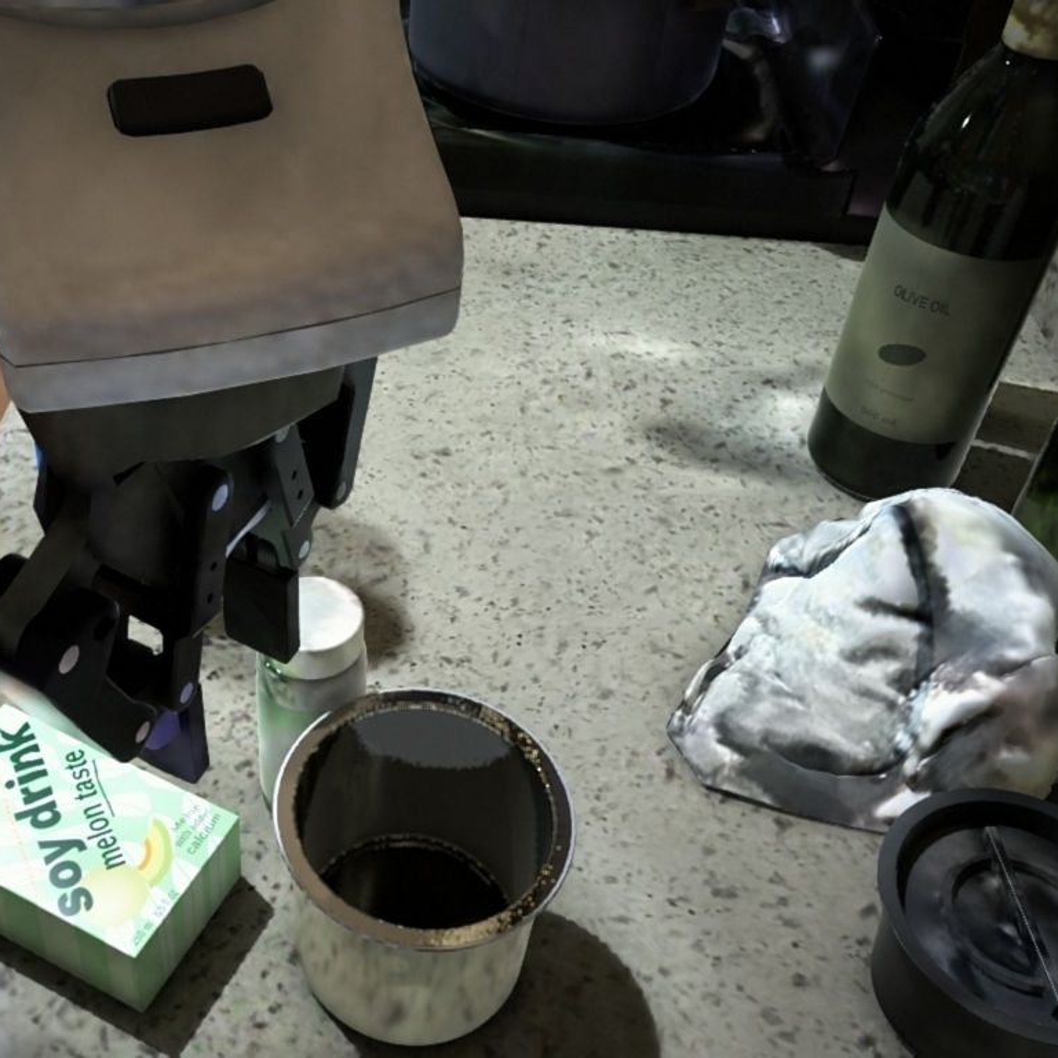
**Not the length, the width: how wide is the steel cup? (Unit: millimeters)**
93 millimetres

**Distance between the steel cup at pixel column 391, row 788 and the dark bottle at pixel column 953, row 244 please
(Unit: millimeters)**
353 millimetres

**How far from the camera would you say the green juice box is? (Unit: millimeters)**
476 millimetres

